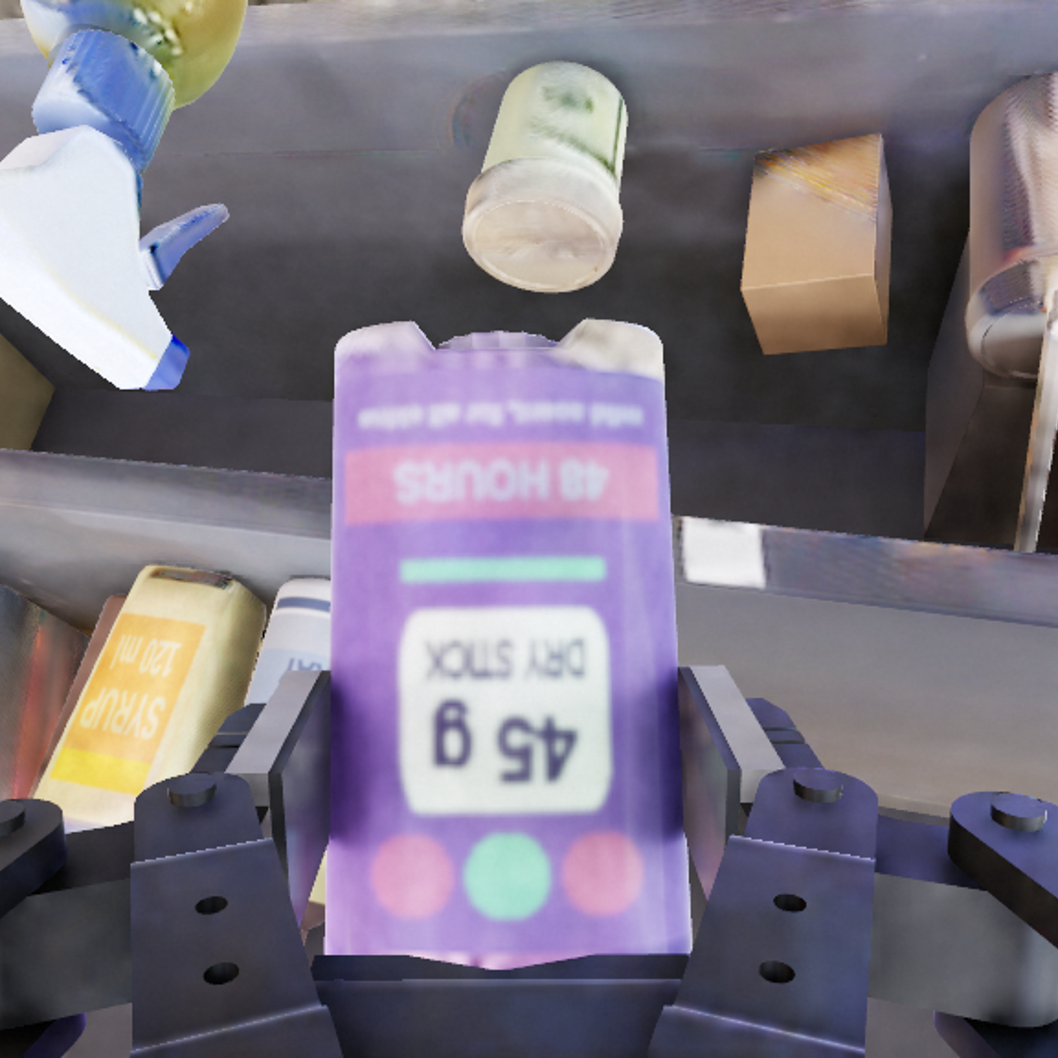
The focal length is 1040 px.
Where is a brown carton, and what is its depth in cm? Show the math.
Pixel: (796, 219)
Edges: (807, 145), (825, 348)
Size in pixels = sqrt((825 - 807)**2 + (348 - 145)**2) = 204 px
Real size ~ 7.1 cm
Distance from the camera = focal length * real size / size in pixels = 1040 * 7.1 / 204 = 36.2 cm
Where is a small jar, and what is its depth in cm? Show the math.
Pixel: (544, 107)
Edges: (500, 111), (624, 138)
Size in pixels = sqrt((624 - 500)**2 + (138 - 111)**2) = 127 px
Real size ~ 4.3 cm
Distance from the camera = focal length * real size / size in pixels = 1040 * 4.3 / 127 = 35.2 cm
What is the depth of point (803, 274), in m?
0.341
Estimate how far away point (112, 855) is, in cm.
10.9
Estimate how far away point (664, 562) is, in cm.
14.9
